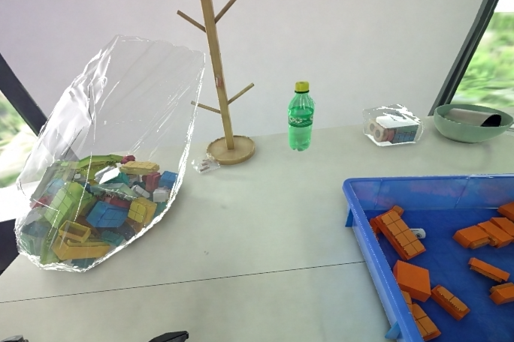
Identify the one closer to the camera: the orange brick located at 478,239 or the green bowl located at 444,124. The orange brick
I need to know which is nearer the camera, the wooden mug tree located at 225,147 or the green soda bottle located at 296,124. The green soda bottle
I need the actual distance from the green soda bottle located at 296,124 to the wooden mug tree located at 225,147, not the on-screen one. Approx. 19.5 cm
What's the distance between the green bowl located at 444,124 and the orange brick located at 478,239? Approx. 32.8 cm
Is the green soda bottle located at 296,124 more than 4 cm in width? (Y/N) Y
